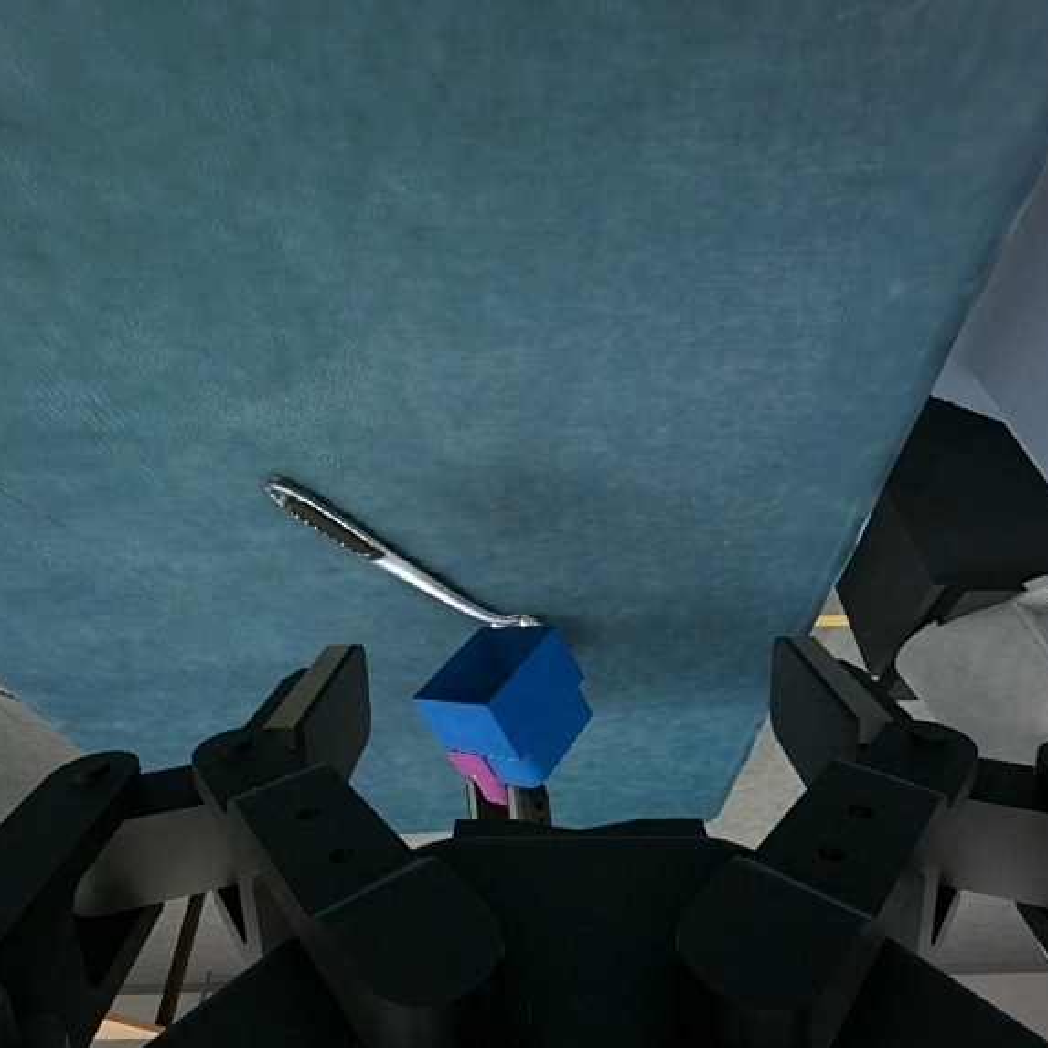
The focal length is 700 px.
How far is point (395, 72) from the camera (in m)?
0.274
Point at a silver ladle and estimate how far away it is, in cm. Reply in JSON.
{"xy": [302, 513], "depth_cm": 44.8}
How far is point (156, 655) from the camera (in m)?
0.597
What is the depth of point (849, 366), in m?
0.380
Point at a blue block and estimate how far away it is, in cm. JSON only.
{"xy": [507, 686], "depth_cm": 34.1}
